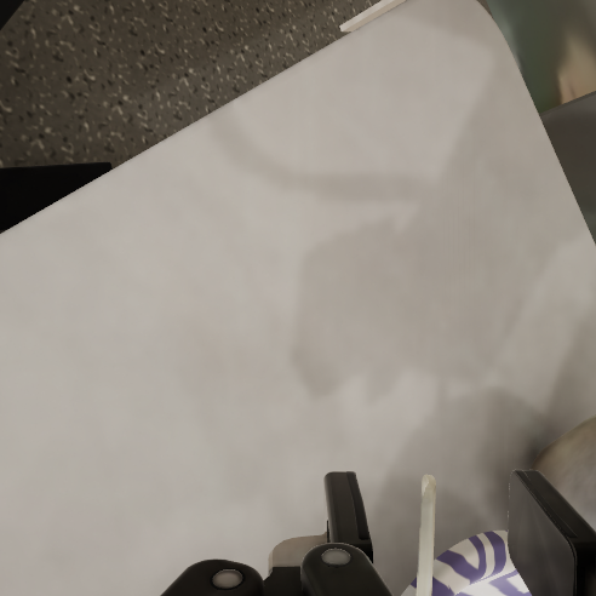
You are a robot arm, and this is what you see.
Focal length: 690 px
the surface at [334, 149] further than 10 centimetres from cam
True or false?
True.
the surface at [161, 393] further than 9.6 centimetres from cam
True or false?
True.
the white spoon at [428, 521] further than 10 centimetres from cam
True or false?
True.
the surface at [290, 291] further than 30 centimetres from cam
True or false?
False.
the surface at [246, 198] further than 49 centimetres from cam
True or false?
False.
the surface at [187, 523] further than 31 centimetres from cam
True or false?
False.
